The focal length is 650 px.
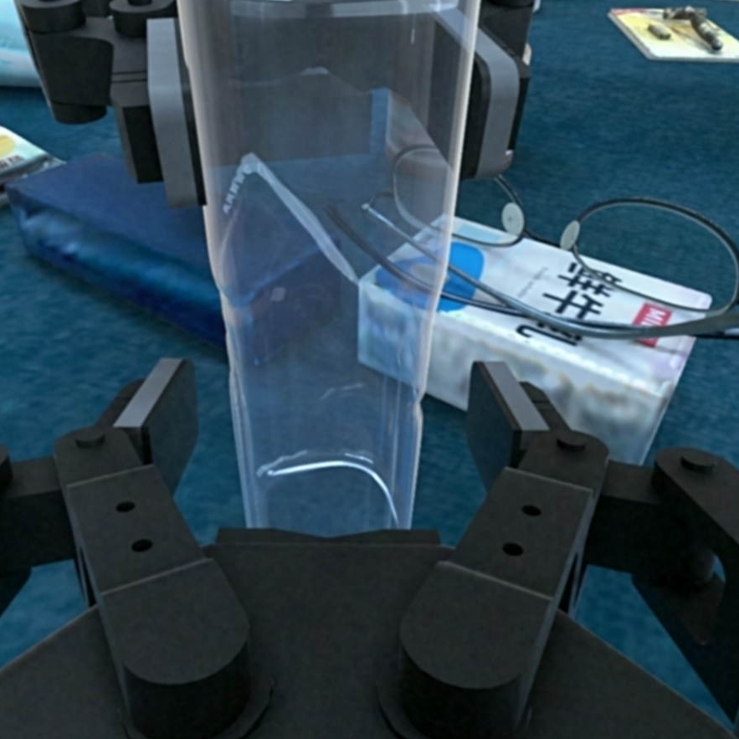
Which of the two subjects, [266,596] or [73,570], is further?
[73,570]

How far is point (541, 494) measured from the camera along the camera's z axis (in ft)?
0.295

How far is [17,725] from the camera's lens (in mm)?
61

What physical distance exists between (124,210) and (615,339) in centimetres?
20.3

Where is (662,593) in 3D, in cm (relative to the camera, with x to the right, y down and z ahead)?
(4.7, 3.6, 10.9)

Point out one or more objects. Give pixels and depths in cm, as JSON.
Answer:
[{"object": "yellow packaged razor", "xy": [686, 24], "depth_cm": 68.7}, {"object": "metal eyeglasses", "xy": [682, 254], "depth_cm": 20.0}, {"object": "blue box", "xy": [158, 289], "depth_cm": 26.2}]

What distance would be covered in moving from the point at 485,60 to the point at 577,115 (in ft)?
1.369

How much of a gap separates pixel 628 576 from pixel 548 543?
0.422 feet

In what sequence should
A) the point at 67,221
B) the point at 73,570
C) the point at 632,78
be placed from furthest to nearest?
the point at 632,78
the point at 67,221
the point at 73,570

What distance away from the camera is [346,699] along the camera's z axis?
0.066 meters

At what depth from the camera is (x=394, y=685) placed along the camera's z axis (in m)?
0.066

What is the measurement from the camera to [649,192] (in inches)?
15.17

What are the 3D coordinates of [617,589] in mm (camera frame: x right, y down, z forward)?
(69, 61, 188)

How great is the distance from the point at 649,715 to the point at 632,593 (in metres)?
0.133

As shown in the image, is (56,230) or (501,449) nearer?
(501,449)

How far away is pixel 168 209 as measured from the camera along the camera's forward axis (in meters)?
0.275

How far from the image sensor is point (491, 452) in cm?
13.6

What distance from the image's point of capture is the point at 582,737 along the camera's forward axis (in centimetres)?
6.3
